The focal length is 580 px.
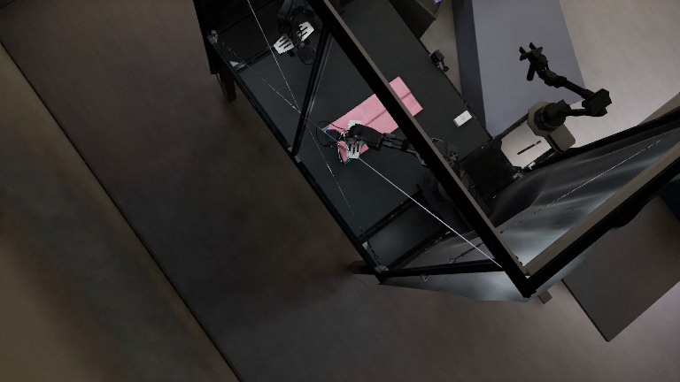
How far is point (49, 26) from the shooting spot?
9.899 ft

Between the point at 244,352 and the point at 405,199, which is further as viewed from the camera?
the point at 244,352

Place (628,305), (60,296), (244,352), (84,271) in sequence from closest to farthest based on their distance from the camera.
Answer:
(60,296)
(84,271)
(628,305)
(244,352)

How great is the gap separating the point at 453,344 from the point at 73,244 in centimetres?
206.0

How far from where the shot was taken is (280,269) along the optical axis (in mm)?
3003

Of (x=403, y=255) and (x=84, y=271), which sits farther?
(x=403, y=255)

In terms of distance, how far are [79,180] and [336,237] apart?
1287mm

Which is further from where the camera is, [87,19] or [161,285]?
[87,19]

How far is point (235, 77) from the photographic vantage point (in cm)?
232.7

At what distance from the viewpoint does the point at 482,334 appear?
309.5 centimetres

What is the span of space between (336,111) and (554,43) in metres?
1.393

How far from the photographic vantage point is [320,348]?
2.975 m

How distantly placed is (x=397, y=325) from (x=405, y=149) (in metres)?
1.356

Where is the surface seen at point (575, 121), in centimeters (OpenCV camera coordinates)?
(135.7, -40.1, 333.4)

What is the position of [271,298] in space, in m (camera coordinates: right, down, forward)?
(-0.354, 0.554, 2.977)

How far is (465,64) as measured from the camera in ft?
10.441

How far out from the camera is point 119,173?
2963 mm

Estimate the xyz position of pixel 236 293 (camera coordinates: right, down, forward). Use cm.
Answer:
(-52.8, 52.4, 295.8)

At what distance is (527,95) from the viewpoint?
2.968m

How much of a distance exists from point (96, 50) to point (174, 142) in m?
0.636

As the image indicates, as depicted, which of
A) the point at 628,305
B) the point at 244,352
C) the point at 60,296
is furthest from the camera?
the point at 244,352

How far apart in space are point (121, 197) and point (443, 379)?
191.5 centimetres

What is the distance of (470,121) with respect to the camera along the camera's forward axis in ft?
8.004
